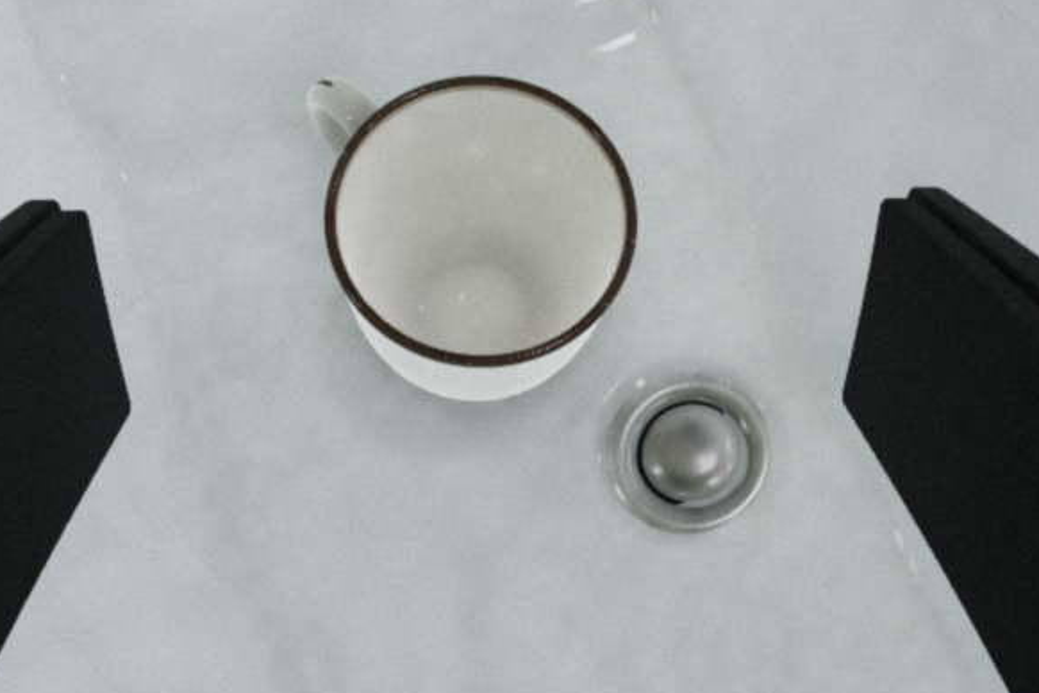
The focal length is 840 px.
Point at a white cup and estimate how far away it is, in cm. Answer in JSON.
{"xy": [432, 240], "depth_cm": 28.7}
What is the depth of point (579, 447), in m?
0.28
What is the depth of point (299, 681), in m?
0.24
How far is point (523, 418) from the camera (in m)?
0.28
